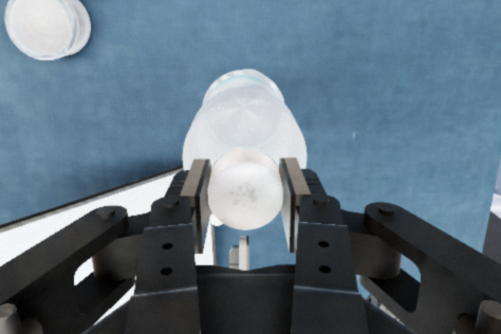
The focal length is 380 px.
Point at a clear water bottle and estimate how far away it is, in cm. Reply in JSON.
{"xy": [233, 106], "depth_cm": 17.2}
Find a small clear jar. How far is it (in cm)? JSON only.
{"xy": [85, 22], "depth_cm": 34.5}
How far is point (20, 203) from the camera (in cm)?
41.8
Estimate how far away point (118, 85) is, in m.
0.377
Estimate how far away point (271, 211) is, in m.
0.149
